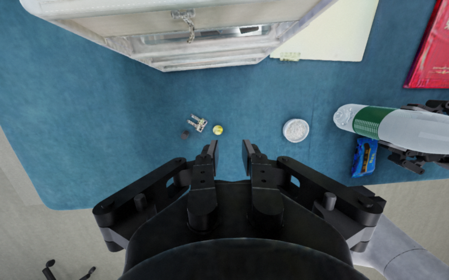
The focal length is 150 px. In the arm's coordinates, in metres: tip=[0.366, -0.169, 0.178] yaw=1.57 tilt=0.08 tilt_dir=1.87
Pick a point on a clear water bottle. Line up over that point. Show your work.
Clear water bottle: at (396, 127)
Going straight down, the gripper lands at: (221, 116)
Gap right in the picture ≈ 0.278 m
Gap up in the picture ≈ -0.005 m
Picture right, in the arm's axes = (cos(yaw), sin(yaw)) = (cos(1.57), sin(1.57)) = (0.001, 1.000)
Picture up, in the arm's axes = (-sin(yaw), cos(yaw)) = (-1.000, 0.001)
Move = gap right × picture right + gap up × picture up = 0.278 × (0.001, 1.000) + (-0.005) × (-1.000, 0.001) = (0.005, 0.278) m
Goal = tip + move = (0.366, -0.169) + (0.005, 0.278) = (0.371, 0.109) m
Distance to move = √(0.005² + 0.278²) = 0.278 m
Lined up to begin with (within 0.02 m)? 0.278 ≥ 0.02, so no
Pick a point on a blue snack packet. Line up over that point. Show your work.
Blue snack packet: at (366, 148)
Going straight down, the gripper lands at: (221, 116)
Gap right in the picture ≈ 0.380 m
Gap up in the picture ≈ -0.098 m
Picture right, in the arm's axes = (cos(yaw), sin(yaw)) = (cos(1.57), sin(1.57)) = (0.001, 1.000)
Picture up, in the arm's axes = (-sin(yaw), cos(yaw)) = (-1.000, 0.001)
Move = gap right × picture right + gap up × picture up = 0.380 × (0.001, 1.000) + (-0.098) × (-1.000, 0.001) = (0.098, 0.380) m
Goal = tip + move = (0.366, -0.169) + (0.098, 0.380) = (0.464, 0.211) m
Distance to move = √(0.098² + 0.380²) = 0.392 m
Lined up to begin with (within 0.02 m)? 0.392 ≥ 0.02, so no
